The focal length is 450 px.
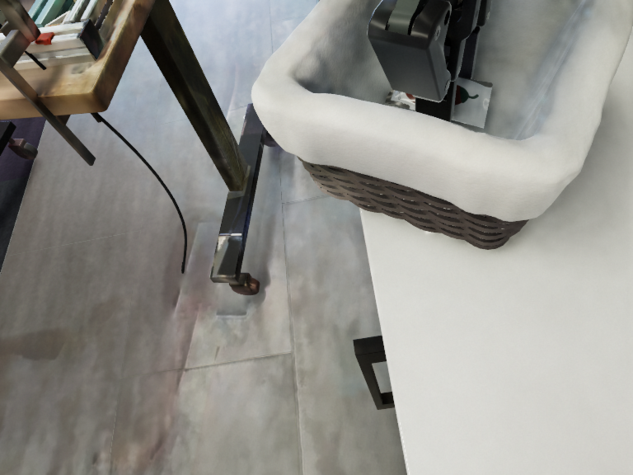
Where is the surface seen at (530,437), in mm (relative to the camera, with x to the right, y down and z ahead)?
(94, 88, 197)

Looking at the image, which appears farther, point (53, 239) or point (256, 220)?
point (53, 239)

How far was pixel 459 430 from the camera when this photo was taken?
20.4 cm

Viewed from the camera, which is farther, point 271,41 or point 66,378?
point 271,41

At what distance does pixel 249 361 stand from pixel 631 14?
1.082m

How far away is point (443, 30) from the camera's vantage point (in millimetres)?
185

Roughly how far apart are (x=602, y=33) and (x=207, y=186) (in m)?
1.373

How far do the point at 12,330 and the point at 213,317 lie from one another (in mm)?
632

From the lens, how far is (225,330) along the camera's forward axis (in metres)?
1.203

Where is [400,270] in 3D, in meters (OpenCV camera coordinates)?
(0.046, 0.018, 0.249)

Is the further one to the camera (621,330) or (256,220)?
(256,220)

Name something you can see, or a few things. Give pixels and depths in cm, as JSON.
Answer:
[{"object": "small packet", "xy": [475, 110], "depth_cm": 27.3}]

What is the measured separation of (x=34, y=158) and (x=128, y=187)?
44.8 cm

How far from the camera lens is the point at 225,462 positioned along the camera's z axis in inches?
40.77

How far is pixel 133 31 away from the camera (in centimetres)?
69.2

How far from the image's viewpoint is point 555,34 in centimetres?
26.8

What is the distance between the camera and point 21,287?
1410 mm

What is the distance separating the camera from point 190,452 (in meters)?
1.061
